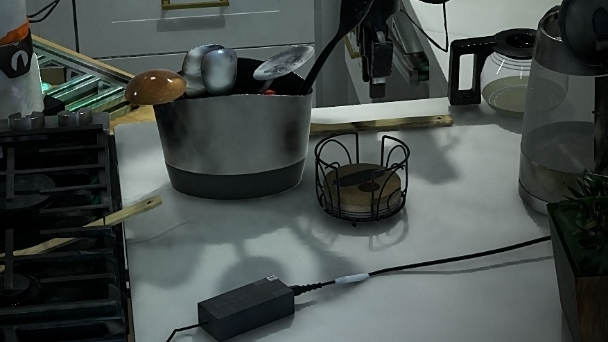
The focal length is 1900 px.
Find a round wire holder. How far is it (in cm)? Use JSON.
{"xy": [317, 157], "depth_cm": 245.2}
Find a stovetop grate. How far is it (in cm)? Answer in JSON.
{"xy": [57, 309], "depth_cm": 224.2}
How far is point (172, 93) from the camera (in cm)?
235.5
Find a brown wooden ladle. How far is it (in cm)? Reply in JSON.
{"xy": [172, 89], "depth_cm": 235.8}
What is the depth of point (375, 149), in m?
2.65
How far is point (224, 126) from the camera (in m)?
2.47
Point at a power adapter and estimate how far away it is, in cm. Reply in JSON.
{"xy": [251, 302], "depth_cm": 224.2}
